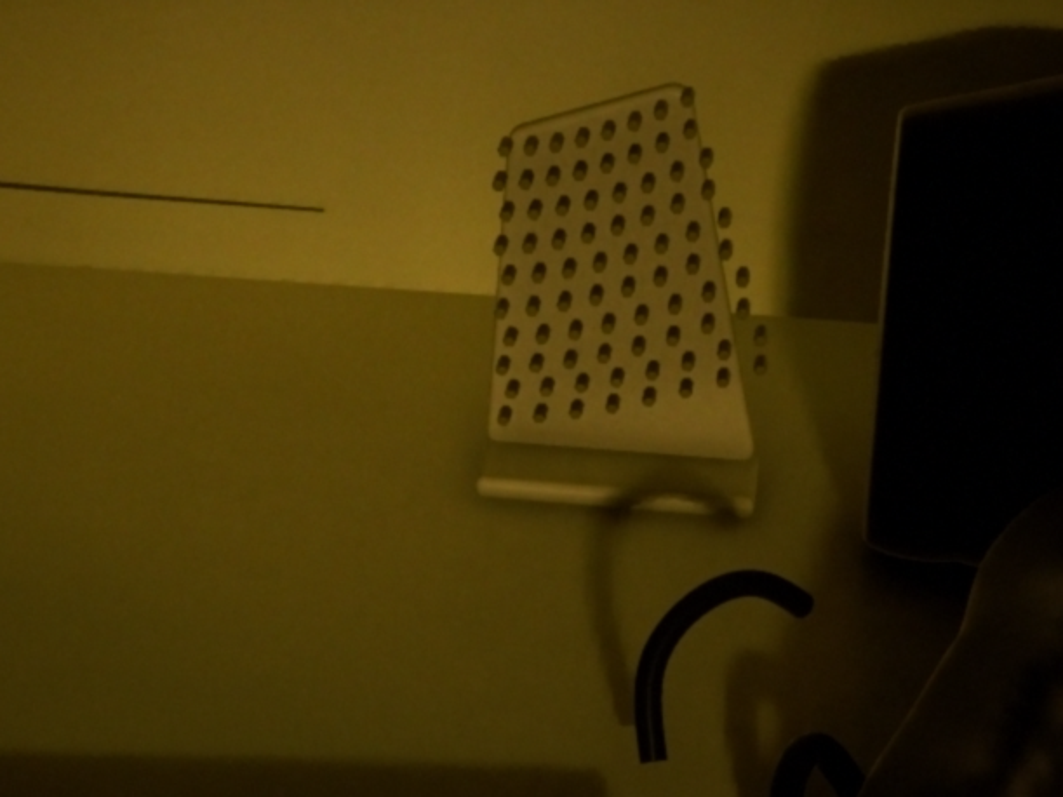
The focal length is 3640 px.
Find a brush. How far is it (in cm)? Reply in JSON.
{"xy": [590, 261], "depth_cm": 74.2}
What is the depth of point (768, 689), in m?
0.669
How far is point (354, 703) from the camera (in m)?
0.658
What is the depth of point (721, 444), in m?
0.755
